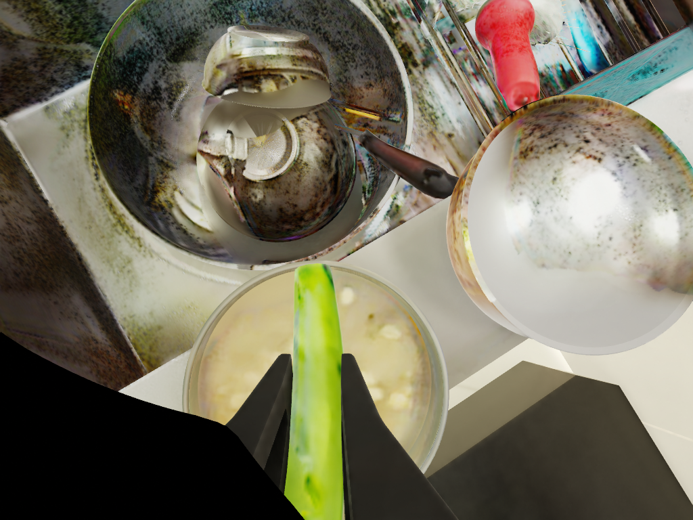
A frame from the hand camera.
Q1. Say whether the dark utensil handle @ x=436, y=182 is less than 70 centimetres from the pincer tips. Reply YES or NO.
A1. YES

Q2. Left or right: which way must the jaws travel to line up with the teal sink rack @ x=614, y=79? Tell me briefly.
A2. I'd say right.

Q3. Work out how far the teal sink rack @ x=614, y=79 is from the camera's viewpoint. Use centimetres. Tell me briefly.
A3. Around 35.1 centimetres.

